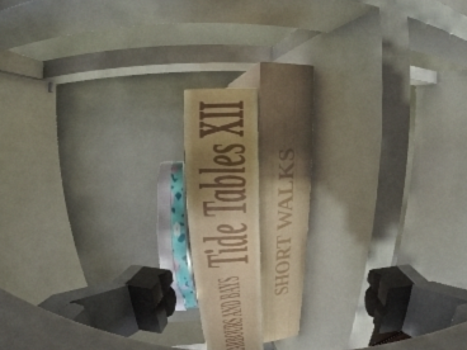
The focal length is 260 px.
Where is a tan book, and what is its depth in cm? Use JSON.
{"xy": [215, 242], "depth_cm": 13.9}
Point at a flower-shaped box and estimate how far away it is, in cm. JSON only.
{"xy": [164, 222], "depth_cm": 14.3}
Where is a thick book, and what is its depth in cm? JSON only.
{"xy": [281, 275], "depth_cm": 16.5}
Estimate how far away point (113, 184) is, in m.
0.260
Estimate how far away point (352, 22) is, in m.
0.106
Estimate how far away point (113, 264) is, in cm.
28.3
